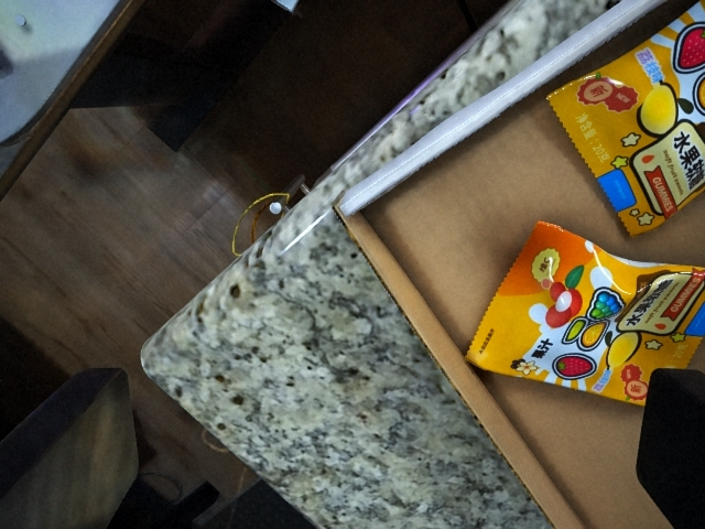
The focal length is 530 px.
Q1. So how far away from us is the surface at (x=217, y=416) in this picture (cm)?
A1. 32.1 cm

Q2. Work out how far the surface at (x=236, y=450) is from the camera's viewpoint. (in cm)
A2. 32.8 cm

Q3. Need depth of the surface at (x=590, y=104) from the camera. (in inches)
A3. 9.6 in

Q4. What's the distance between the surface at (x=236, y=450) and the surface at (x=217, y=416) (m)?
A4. 0.026 m

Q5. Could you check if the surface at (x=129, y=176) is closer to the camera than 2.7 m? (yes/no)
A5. yes

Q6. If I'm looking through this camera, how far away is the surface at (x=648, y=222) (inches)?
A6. 10.4 in

